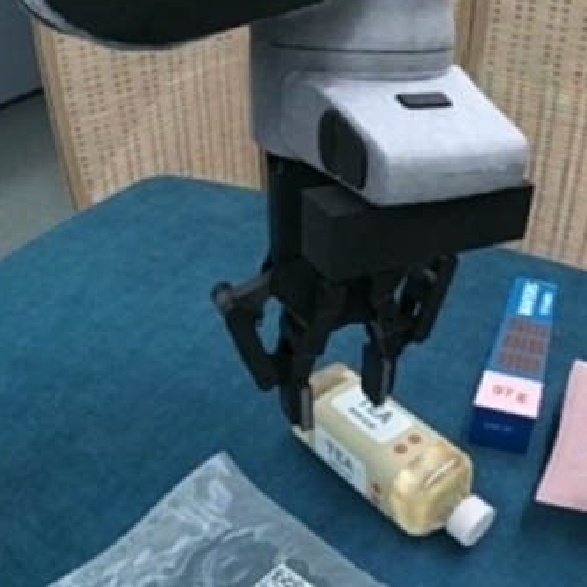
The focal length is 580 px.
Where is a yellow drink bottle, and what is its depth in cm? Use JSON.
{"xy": [398, 455], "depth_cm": 40.7}
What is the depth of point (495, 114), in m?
0.202
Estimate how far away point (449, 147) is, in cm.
18.0
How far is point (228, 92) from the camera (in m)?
1.198
